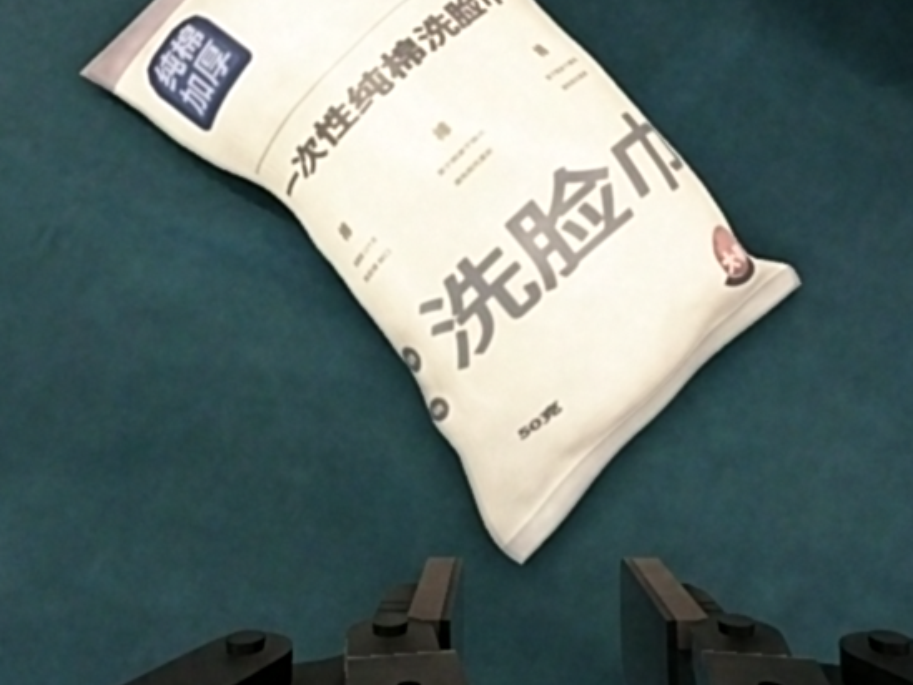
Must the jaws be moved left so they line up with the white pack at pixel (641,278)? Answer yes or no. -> No
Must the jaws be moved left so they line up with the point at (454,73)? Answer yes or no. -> Yes
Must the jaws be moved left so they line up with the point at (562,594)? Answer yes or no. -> No
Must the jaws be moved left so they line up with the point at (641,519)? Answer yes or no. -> No
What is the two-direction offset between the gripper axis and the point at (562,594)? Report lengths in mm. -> Right 10 millimetres / down 18 millimetres
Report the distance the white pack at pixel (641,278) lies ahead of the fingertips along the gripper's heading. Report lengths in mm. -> Approx. 45 millimetres
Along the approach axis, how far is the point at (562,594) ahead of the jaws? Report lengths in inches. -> Approx. 2.9 inches
